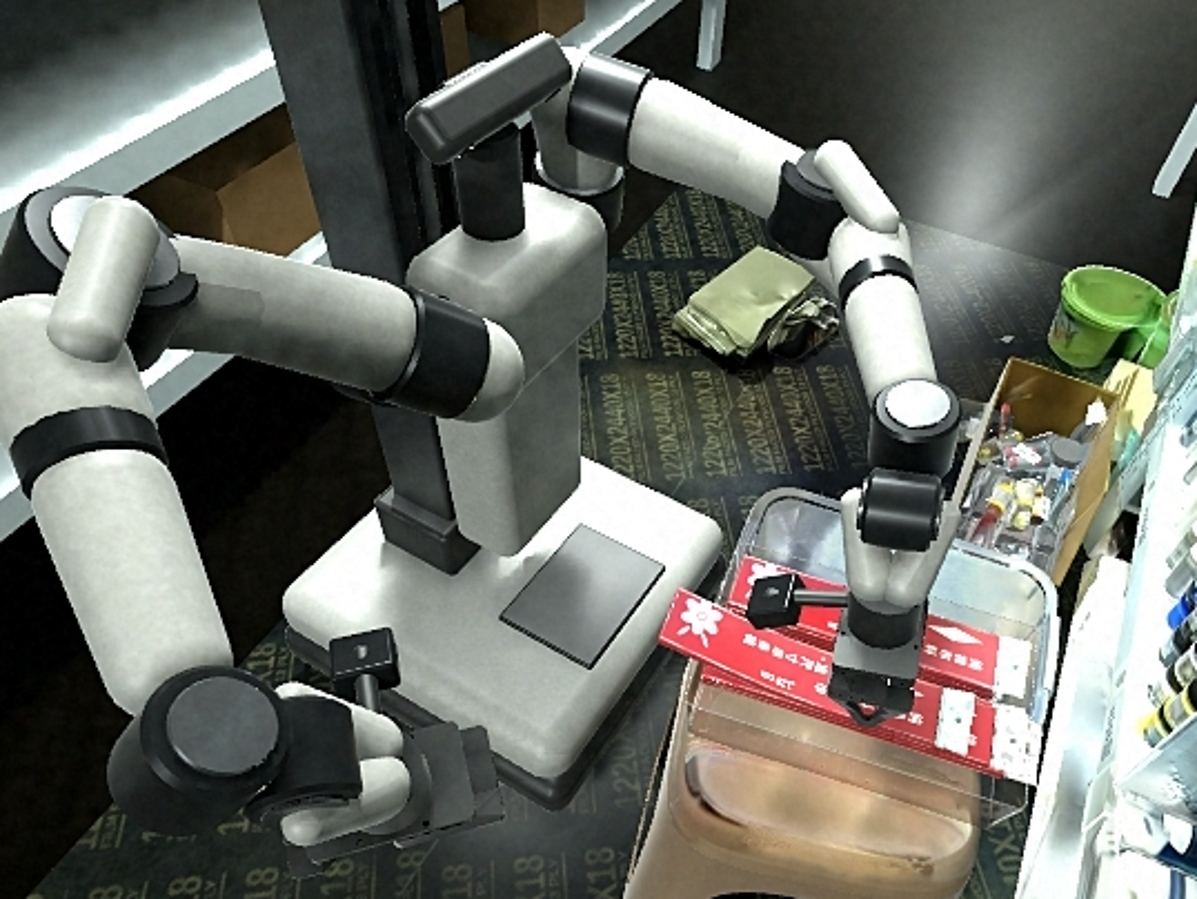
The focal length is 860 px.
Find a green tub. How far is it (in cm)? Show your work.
Location: (1122, 319)
Opposite edges: (1092, 371), (1119, 269)
Size in the image = √((1119 − 1092)² + (371 − 269)²) = 106 px
Real size ≈ 24.2 cm
Depth = focal length × real size ÷ size in the image = 860 × 24.2 ÷ 106 = 196.3 cm
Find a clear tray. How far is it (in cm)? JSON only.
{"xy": [984, 808], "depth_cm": 72.5}
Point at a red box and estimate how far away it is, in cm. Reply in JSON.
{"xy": [690, 619], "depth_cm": 78.5}
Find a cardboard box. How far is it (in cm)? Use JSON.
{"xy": [1057, 390], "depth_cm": 155.4}
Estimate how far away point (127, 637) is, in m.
0.386
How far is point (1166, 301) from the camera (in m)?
1.763
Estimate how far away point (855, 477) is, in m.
1.643
